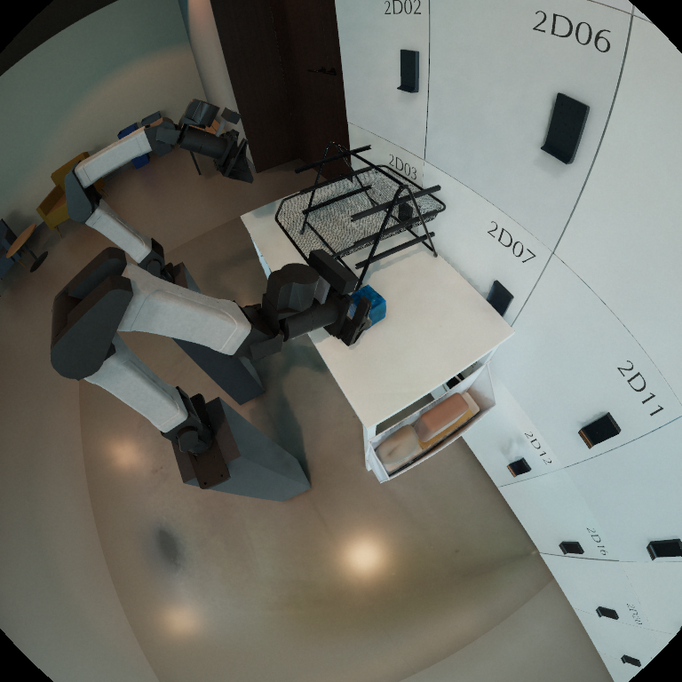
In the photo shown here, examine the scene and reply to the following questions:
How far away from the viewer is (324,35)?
118.8cm

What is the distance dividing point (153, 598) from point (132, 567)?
0.184 metres

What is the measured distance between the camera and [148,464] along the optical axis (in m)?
1.257

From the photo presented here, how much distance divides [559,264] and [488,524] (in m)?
1.081

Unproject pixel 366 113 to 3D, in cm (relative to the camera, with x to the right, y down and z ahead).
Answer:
(7.3, -65.5, 71.3)

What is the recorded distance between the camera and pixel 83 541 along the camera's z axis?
3.314 feet

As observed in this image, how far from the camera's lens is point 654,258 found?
10.22 inches

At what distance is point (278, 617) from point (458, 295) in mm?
1359

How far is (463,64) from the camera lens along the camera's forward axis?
366 millimetres

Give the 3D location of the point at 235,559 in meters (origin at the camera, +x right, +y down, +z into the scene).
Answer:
(-0.446, 0.927, 1.018)

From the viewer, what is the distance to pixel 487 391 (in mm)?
787

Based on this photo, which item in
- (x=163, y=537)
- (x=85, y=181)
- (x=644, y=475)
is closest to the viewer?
(x=644, y=475)

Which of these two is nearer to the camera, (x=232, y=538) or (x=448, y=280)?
(x=448, y=280)

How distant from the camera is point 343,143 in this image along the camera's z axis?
1.811 metres

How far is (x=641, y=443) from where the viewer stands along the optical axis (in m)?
0.367

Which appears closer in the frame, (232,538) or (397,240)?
(397,240)

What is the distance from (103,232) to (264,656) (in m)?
1.617
